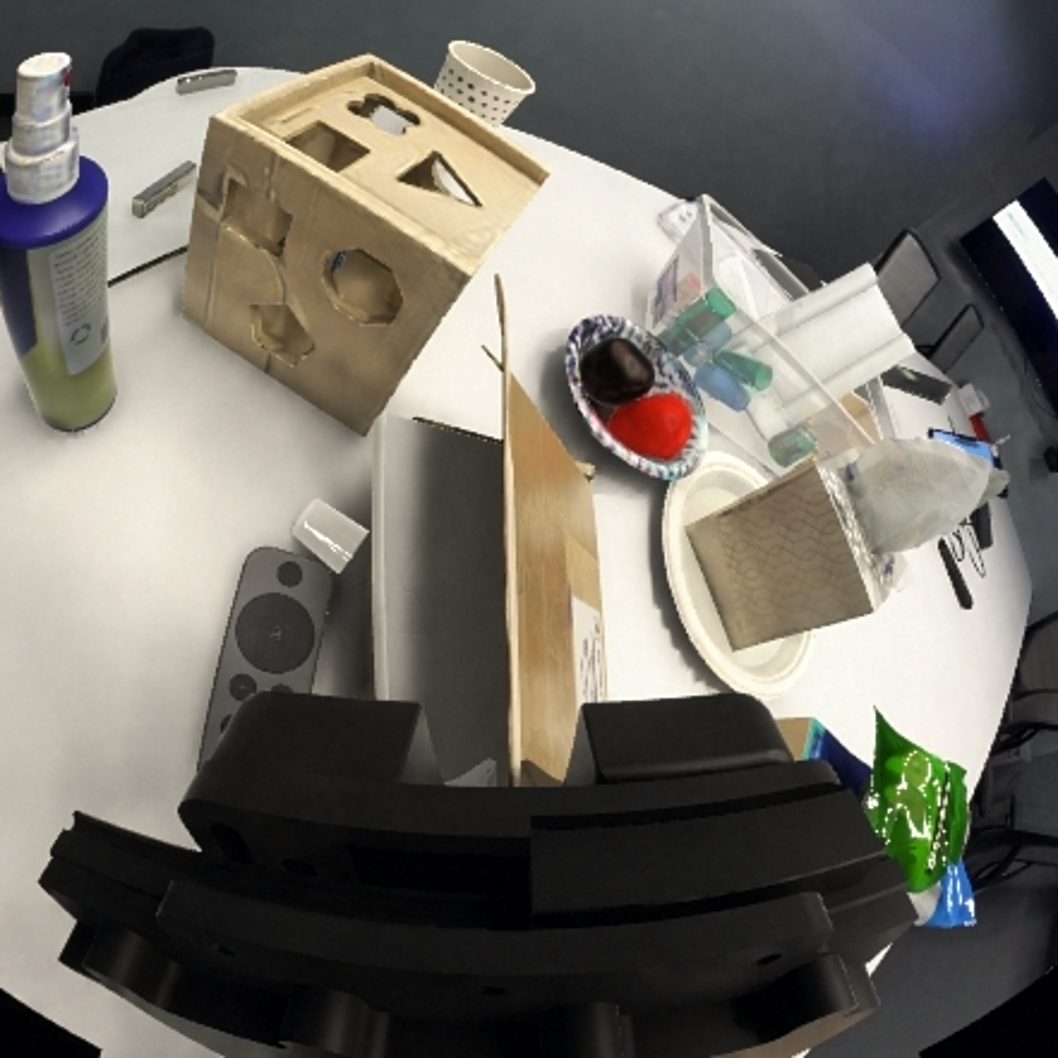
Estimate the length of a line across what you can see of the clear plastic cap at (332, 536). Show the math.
Physical size ≈ 3.3 cm
Edges: (301, 513), (354, 553)
Size in the image = √((354 − 301)² + (553 − 513)²) = 66 px
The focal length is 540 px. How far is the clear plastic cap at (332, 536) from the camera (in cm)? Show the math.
Distance = focal length × physical size / size in the image = 540 × 3.3 / 66 = 27.0 cm
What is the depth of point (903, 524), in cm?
30.4
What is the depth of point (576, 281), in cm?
50.0
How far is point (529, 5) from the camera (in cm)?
122.0
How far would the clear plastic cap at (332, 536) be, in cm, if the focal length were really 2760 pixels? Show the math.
Distance = focal length × physical size / size in the image = 2760 × 3.3 / 66 = 138.0 cm
